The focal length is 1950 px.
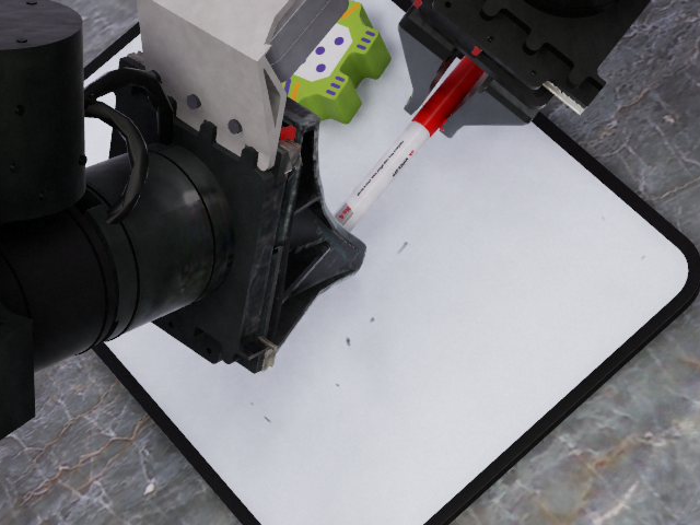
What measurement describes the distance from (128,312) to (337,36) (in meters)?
0.258

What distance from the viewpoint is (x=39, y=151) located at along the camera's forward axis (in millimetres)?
597

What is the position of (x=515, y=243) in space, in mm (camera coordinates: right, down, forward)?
(70, -8, 820)

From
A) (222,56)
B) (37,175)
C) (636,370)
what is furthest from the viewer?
(636,370)

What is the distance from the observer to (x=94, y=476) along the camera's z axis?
0.830 metres

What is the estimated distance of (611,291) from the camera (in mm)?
796

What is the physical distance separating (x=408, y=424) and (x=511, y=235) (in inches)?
3.68

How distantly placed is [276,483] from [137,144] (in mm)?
208

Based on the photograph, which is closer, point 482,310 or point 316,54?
point 482,310

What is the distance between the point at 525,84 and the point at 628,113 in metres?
0.137

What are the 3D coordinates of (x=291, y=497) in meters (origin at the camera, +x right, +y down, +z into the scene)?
(-0.024, 0.096, 0.795)

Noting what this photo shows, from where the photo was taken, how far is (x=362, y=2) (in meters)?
0.902

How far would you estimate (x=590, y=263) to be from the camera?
0.805m

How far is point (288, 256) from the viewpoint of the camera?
0.707 metres

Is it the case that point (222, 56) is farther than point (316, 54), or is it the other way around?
point (316, 54)

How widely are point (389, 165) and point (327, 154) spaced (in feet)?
0.283

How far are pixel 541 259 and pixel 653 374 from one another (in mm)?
71

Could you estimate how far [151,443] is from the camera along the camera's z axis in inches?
32.68

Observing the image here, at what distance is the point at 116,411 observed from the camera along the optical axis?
0.842m

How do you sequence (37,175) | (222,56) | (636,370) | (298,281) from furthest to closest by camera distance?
(636,370) > (298,281) > (222,56) > (37,175)

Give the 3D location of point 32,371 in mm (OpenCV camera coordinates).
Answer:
(-97, 33, 598)

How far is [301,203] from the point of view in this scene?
700 millimetres
